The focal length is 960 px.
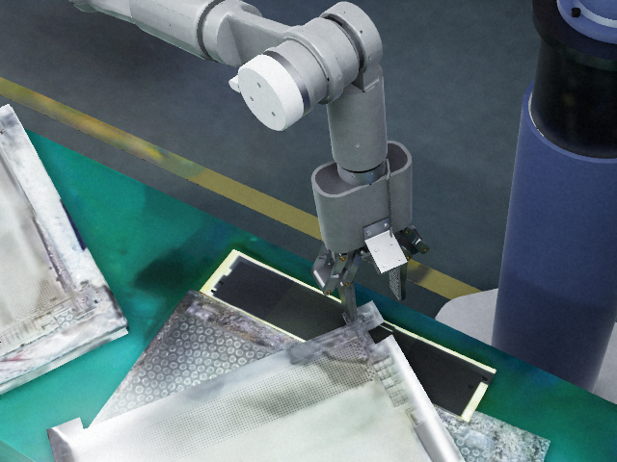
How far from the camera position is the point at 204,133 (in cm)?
228.6

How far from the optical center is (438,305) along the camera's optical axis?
1928 millimetres

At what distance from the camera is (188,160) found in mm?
2233

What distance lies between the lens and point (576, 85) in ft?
3.404

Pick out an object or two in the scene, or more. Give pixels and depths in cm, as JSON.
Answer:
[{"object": "flat black rectangular sheet", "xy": [271, 293], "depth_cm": 105.3}, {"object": "silvery dotted sheet", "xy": [201, 343], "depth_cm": 102.0}]

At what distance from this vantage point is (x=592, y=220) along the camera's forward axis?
1.173 metres

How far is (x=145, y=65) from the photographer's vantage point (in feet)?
8.054

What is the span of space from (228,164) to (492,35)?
0.763 metres

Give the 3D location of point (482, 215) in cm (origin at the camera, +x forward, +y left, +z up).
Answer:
(206.5, -37.4, 3.4)

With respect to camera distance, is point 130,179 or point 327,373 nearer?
point 327,373

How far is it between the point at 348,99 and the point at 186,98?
5.433 feet

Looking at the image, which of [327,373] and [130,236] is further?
[130,236]

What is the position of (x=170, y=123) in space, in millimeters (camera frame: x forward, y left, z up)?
(2315, 333, 259)

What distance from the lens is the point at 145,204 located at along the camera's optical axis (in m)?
1.153

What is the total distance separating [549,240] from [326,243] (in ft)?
1.455

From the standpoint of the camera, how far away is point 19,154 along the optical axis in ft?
3.923

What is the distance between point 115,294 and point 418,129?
1296 mm
